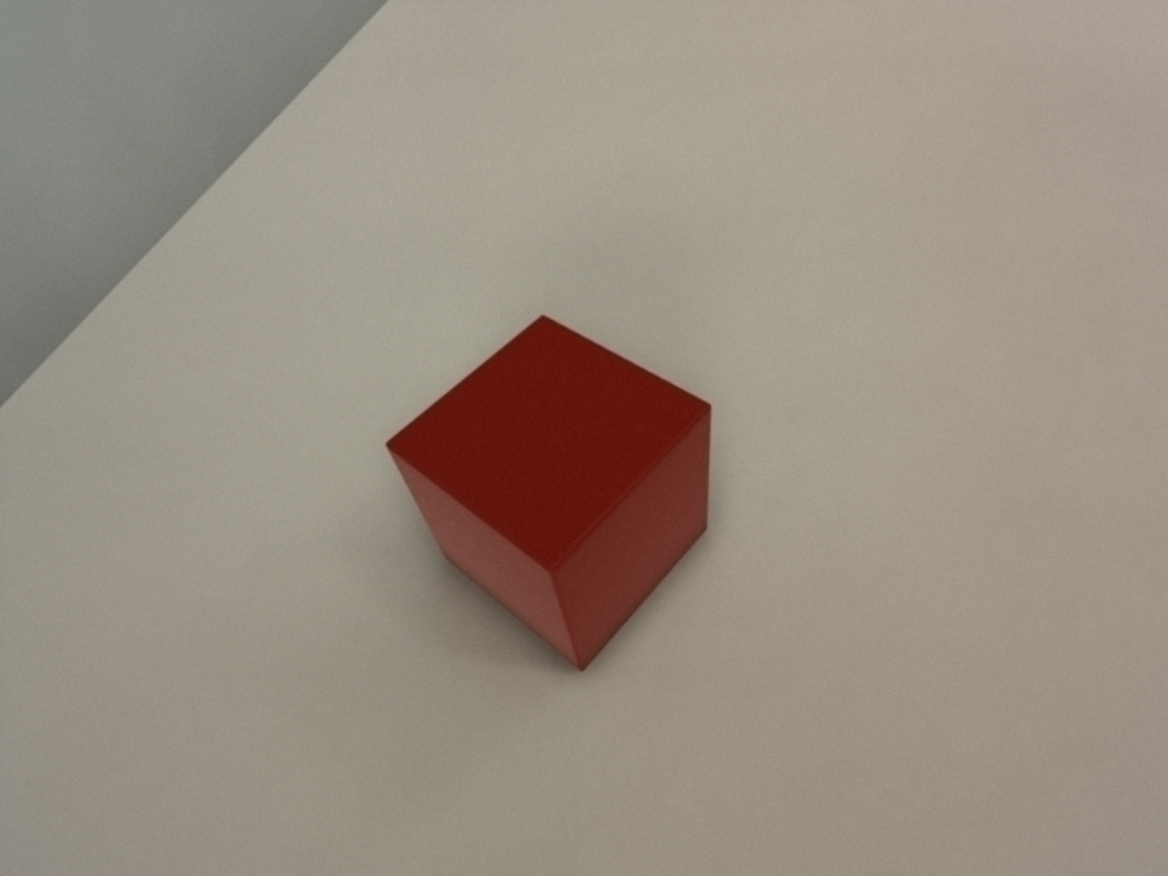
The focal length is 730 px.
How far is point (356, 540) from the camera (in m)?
0.189
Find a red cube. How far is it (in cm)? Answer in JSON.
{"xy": [507, 501], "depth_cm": 13.4}
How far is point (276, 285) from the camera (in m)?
0.262
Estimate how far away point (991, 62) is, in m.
0.307
